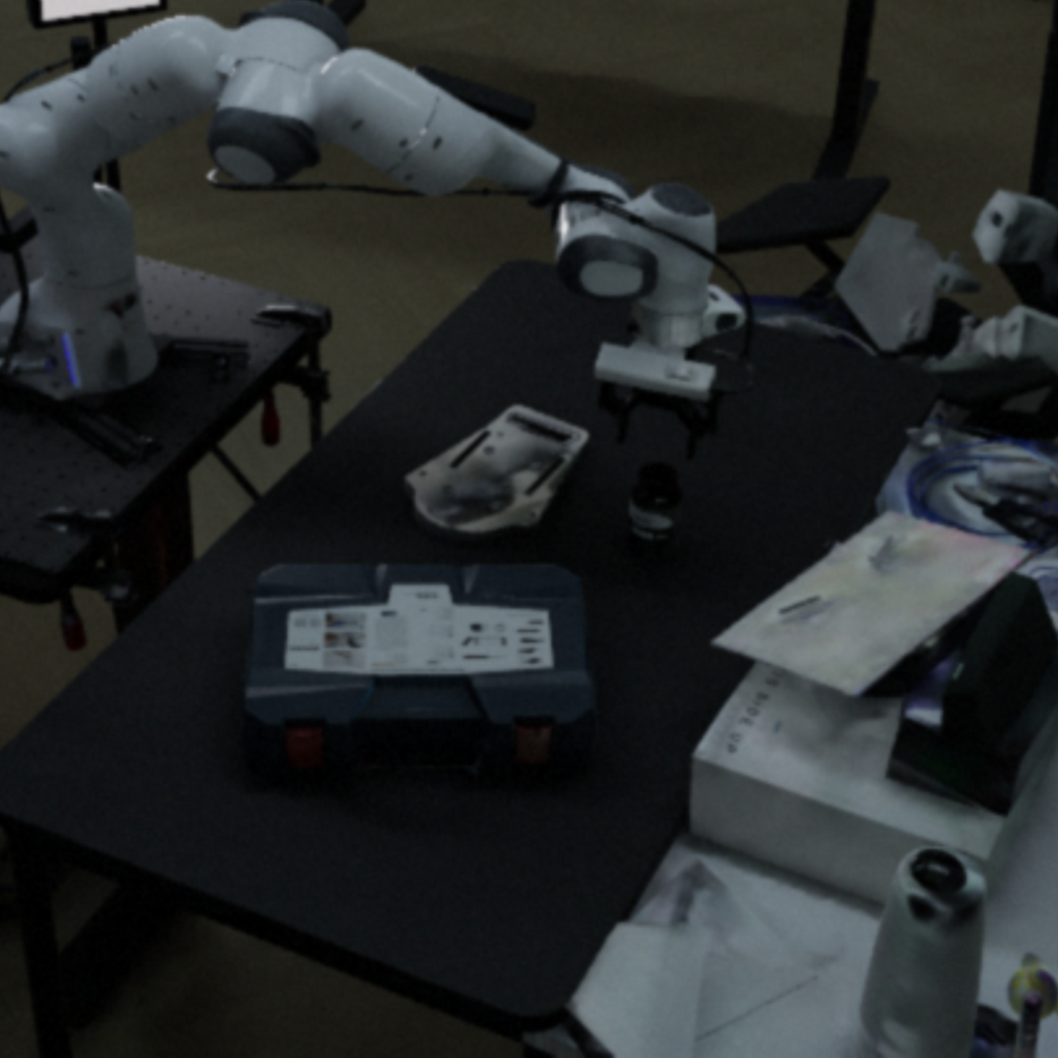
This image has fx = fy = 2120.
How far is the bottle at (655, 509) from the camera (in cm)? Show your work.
Real span ~ 12.3 cm
Opposite edges: (651, 561), (659, 462)
Span in pixels = sqrt((659 - 651)**2 + (561 - 462)**2) = 99 px
Depth = focal length * real span / span in pixels = 2120 * 12.3 / 99 = 263.4 cm
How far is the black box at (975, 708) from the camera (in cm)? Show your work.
Real span ~ 24.3 cm
Opposite edges: (926, 791), (1042, 598)
Span in pixels = sqrt((1042 - 926)**2 + (791 - 598)**2) = 225 px
Depth = focal length * real span / span in pixels = 2120 * 24.3 / 225 = 229.0 cm
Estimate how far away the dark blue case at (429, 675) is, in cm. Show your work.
Real span ~ 37.4 cm
Opposite edges: (243, 675), (593, 675)
Span in pixels = 593 - 243 = 350 px
Depth = focal length * real span / span in pixels = 2120 * 37.4 / 350 = 226.5 cm
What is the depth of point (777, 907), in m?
2.20
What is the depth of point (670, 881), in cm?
221.8
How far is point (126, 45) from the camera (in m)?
2.31
